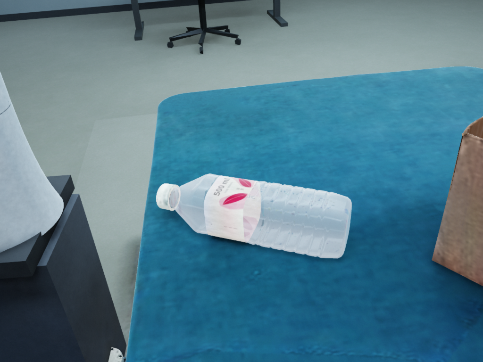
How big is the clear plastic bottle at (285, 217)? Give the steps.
Actual size: about 20.3 cm
Edges: (169, 199), (349, 228)
Size in pixels = sqrt((349 - 169)^2 + (228 - 199)^2) = 182 px
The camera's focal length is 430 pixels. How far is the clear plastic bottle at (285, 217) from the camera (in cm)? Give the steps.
Distance from the camera = focal length * actual size / size in pixels = 430 * 20.3 / 182 = 48.0 cm
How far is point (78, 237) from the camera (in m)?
0.574
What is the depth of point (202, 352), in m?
0.367
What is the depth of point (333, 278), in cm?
43.0
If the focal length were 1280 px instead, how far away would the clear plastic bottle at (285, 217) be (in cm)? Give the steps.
Distance from the camera = focal length * actual size / size in pixels = 1280 * 20.3 / 182 = 142.8 cm
